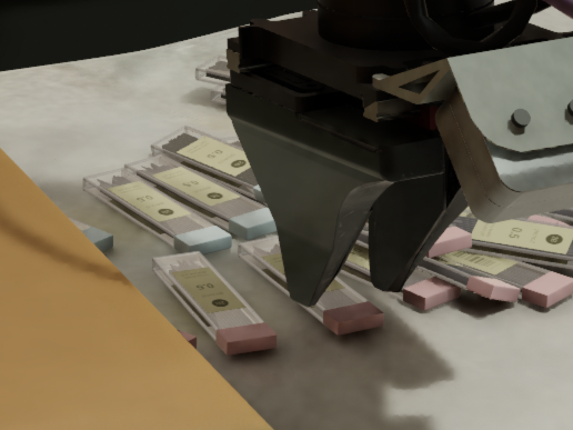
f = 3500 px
### How far away does the spot at (357,150) sit from the point where this was shot? Answer in mm.
1095

### What distance is the pink capped clear case at pixel (471,281) from the camera at? Answer in mm.
1208

### How far does the spot at (167,18) lie from the point of view of this shot? Answer in mm.
2568

### How far away does the spot at (398,177) sit from the point where this was shot? Answer in mm.
1084

### How far does the camera sit from the spot at (60,382)? Answer in mm.
981

### Quick one: depth of the spot at (337,225)? Answer in mm.
1140

